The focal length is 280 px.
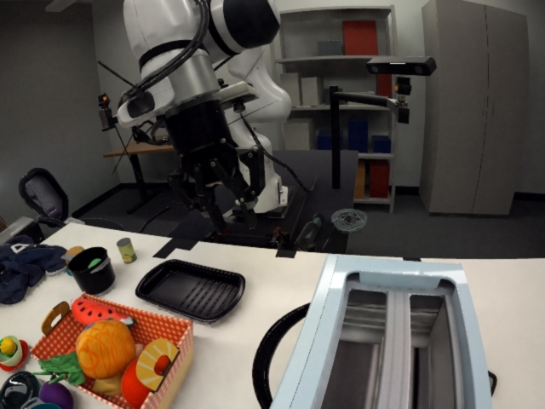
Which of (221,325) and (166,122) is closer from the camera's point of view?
(166,122)

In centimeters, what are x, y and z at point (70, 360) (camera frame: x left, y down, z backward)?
(28.4, 21.8, -27.1)

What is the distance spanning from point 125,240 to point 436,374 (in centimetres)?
76.4

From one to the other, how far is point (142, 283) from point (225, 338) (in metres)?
0.252

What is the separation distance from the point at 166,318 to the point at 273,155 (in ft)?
4.761

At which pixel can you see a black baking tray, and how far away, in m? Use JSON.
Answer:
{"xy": [209, 291], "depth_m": 0.582}

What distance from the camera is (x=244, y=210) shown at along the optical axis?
352 mm

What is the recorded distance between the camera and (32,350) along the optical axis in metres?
0.293

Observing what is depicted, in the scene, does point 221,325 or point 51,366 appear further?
point 221,325

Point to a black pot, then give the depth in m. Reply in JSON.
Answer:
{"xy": [93, 284], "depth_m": 0.550}

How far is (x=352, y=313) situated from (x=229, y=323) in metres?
0.254

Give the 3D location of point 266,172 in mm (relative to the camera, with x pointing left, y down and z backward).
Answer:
(17, -101, -866)

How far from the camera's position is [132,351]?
0.327m

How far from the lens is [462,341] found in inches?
7.68

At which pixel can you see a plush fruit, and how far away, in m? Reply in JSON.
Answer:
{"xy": [105, 343], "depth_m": 0.296}

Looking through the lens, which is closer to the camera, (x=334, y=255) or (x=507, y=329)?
(x=334, y=255)

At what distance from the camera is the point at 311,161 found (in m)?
1.560

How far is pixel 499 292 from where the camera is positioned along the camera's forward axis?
1.470 feet

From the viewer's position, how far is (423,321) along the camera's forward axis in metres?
0.322

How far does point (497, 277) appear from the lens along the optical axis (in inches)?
19.29

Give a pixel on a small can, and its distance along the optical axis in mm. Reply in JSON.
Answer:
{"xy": [129, 253], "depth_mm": 692}
